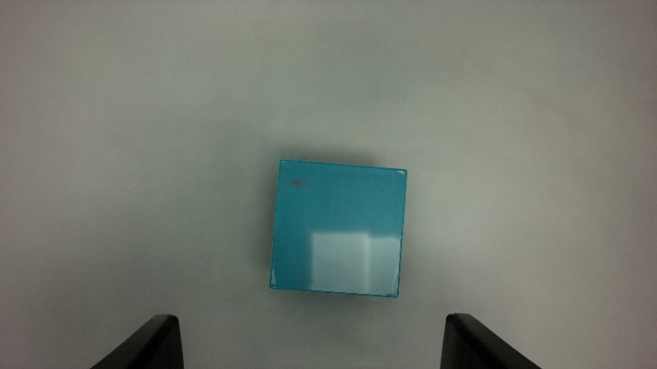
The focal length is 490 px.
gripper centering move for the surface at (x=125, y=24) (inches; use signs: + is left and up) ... (3, 3)
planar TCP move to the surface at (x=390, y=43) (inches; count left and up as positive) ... (-1, 3)
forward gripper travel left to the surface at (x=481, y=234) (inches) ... 3
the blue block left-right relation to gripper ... right
